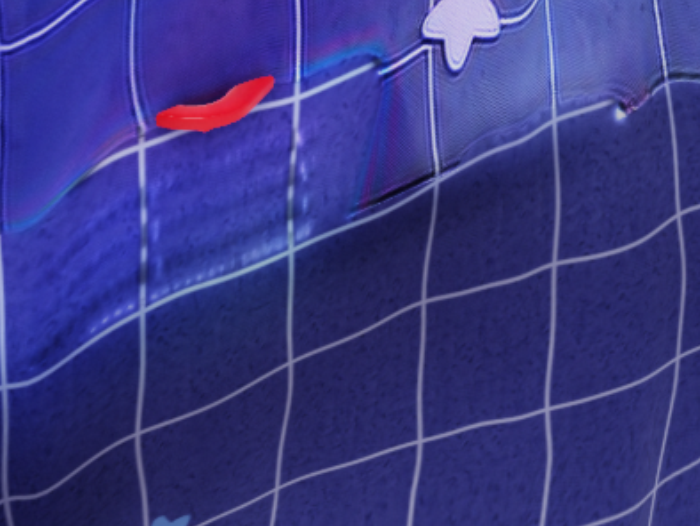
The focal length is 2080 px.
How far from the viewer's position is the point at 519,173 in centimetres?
134.2

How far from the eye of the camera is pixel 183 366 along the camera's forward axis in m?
1.224

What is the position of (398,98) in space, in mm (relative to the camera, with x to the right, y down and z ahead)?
(29, -98, 1244)

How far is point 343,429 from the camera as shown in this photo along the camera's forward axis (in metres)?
1.369

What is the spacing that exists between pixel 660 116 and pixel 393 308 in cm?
23.9

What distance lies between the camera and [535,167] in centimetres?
135.2

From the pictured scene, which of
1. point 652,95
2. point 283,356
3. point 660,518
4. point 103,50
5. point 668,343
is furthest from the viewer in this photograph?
point 660,518

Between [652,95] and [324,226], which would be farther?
[652,95]

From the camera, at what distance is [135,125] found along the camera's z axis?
1122mm

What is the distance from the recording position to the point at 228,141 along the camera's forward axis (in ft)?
3.829

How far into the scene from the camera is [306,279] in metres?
1.257

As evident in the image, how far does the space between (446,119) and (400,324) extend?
144 millimetres

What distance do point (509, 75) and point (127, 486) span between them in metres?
0.347

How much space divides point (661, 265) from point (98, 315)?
0.468 m

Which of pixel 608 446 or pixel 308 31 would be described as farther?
pixel 608 446

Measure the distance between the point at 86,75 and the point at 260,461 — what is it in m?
0.355

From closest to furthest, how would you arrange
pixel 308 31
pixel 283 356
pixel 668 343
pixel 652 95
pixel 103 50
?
pixel 103 50 → pixel 308 31 → pixel 283 356 → pixel 652 95 → pixel 668 343

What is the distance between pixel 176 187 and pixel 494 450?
390 mm

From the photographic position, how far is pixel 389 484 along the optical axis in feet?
4.681

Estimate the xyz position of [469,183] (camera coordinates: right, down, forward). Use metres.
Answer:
(0.076, -0.050, 1.318)

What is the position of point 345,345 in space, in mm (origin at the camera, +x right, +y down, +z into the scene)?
(-3, 52, 1317)

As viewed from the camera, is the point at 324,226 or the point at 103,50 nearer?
the point at 103,50

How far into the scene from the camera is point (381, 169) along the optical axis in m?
1.255
